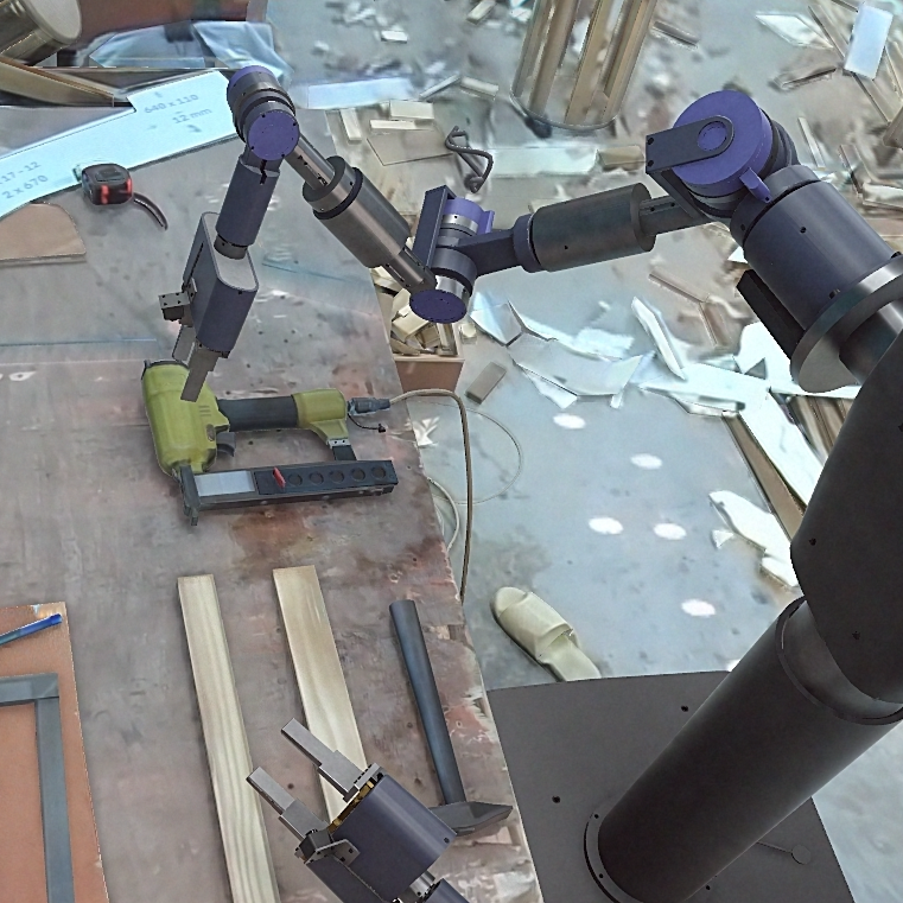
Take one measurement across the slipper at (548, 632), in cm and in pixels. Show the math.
Real span ≈ 9.7 cm
Opposite edges: (528, 654), (562, 619)
Span in the image = sqrt((562 - 528)^2 + (654 - 619)^2) = 49 px
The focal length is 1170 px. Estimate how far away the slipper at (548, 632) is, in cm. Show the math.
Distance from the camera = focal length * real span / span in the image = 1170 * 9.7 / 49 = 231.6 cm
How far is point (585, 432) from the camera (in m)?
2.69
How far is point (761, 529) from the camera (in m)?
2.58
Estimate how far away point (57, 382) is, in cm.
158.1
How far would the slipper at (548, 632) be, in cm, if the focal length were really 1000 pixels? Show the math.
Distance from the camera = focal length * real span / span in the image = 1000 * 9.7 / 49 = 198.0 cm
